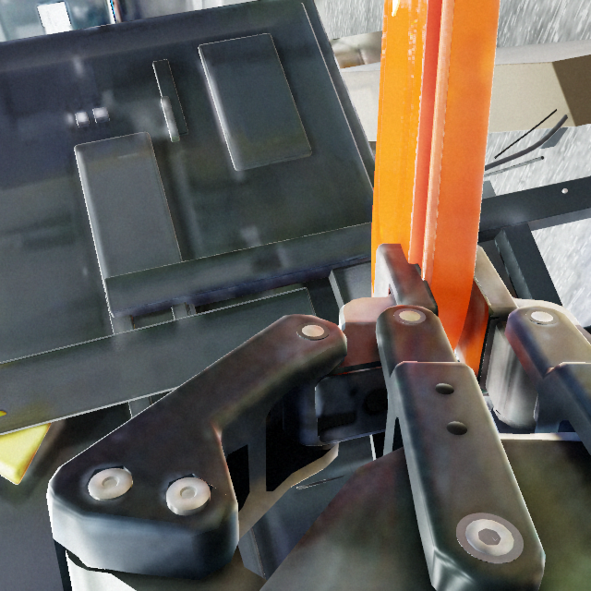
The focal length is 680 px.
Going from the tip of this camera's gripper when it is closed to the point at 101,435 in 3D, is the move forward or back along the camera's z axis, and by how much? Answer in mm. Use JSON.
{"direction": "forward", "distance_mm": 865}

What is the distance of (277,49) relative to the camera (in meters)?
1.33

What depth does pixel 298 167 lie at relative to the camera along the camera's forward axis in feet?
4.07

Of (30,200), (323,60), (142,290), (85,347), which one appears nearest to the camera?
(85,347)

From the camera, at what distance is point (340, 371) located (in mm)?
118

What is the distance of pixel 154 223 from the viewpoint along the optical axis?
3.749 feet

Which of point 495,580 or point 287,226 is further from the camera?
point 287,226

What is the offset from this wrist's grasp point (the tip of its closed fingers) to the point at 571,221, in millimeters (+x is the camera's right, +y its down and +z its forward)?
(473, -132, 1070)

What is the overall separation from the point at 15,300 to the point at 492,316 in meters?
1.09

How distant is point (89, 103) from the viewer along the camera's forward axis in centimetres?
124.9

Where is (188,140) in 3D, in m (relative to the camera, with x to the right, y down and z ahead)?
(-0.196, -0.284, 1.240)

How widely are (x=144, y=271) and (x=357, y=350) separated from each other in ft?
3.21

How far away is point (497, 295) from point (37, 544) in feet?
3.27

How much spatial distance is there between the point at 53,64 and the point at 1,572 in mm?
889

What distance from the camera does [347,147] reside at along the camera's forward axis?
1283 millimetres

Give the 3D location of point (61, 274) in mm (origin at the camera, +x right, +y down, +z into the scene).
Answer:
(-389, -35, 1123)

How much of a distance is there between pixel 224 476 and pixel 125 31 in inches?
55.18

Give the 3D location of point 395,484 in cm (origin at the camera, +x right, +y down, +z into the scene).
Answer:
(1.3, 2.5, 8.9)

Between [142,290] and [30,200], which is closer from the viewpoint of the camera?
[142,290]

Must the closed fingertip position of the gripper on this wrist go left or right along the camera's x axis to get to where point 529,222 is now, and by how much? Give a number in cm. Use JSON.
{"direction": "right", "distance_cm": 37.6}

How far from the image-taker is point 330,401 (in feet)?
0.39

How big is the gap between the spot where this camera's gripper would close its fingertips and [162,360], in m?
0.86

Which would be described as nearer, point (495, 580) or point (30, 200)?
point (495, 580)

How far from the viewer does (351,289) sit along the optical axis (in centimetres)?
111.6

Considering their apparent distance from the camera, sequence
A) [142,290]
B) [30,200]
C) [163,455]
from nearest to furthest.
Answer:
[163,455], [142,290], [30,200]

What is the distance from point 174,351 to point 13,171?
0.47 metres

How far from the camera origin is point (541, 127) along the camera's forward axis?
4.434 ft
